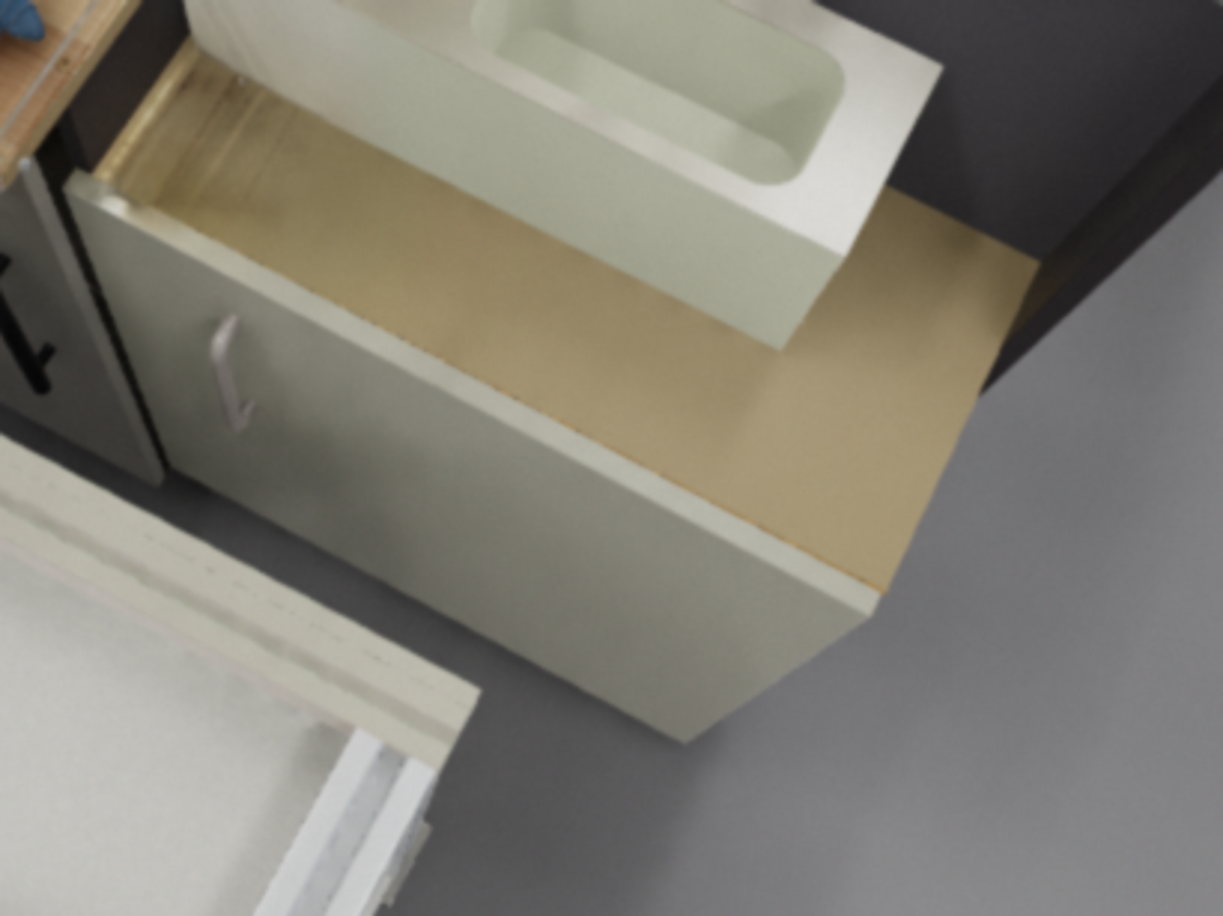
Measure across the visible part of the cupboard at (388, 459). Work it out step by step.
Real span ≈ 45.0 cm
Endpoints: (110, 312), (788, 670)
Span in the image = √((788 − 110)² + (670 − 312)²) = 767 px
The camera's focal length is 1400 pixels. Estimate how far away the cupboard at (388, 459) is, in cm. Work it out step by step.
Distance from the camera = focal length × real span / span in the image = 1400 × 45.0 / 767 = 82.1 cm
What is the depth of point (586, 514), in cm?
73.8
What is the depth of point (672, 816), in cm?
107.6
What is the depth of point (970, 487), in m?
1.158
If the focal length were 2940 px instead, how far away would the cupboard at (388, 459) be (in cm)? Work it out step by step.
Distance from the camera = focal length × real span / span in the image = 2940 × 45.0 / 767 = 172.5 cm
